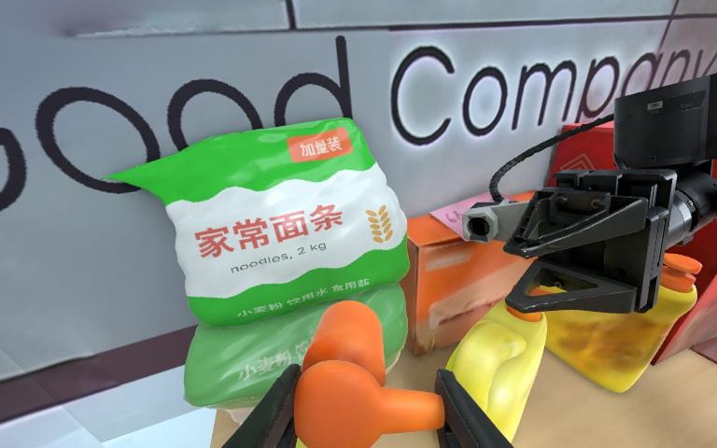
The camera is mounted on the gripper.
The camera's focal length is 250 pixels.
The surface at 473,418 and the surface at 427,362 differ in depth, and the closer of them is the surface at 473,418.
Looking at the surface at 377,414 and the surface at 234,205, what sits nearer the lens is the surface at 377,414.
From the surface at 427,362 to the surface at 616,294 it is 13.8 inches.
